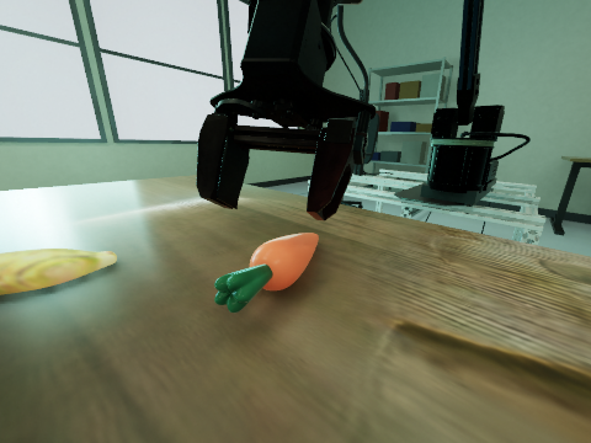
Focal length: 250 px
### depth check: the point at (168, 420) beyond the point at (507, 329)? (yes/no)
no

### depth from camera for the orange carrot at pixel (285, 263)
(Unit: millimeters)
141 millimeters

### Could you estimate how far the point at (448, 398) is from the camera, in millimeters?
85 millimeters

### camera-to-point at (202, 139) minus camera-to-point at (349, 406), in millimeters?
60 millimeters

### distance camera the point at (232, 323)
(Unit: millimeters)
131 millimeters

### Between the point at (202, 139) and the orange carrot at pixel (285, 263), what's the distance, in millimeters?
82 millimeters

### Please report the distance between the lens and the point at (467, 161). (Unit: millimeters)
349 millimeters

